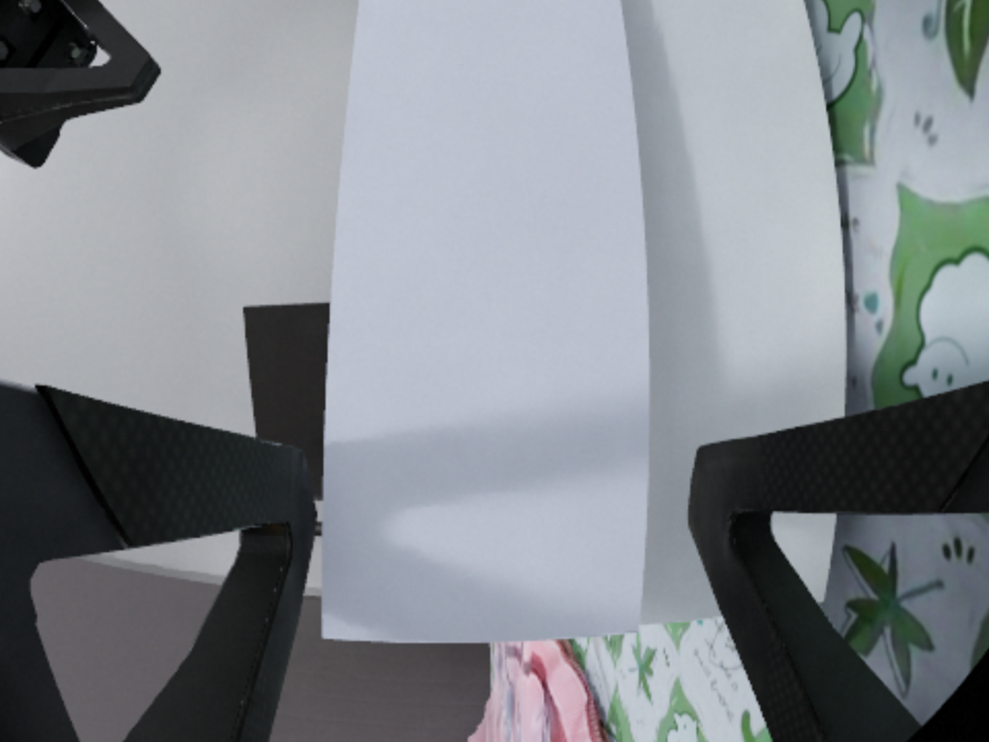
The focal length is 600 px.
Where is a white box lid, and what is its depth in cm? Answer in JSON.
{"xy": [497, 66], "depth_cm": 9.1}
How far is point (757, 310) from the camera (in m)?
0.095
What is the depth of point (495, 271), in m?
0.085
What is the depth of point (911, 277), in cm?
7.9
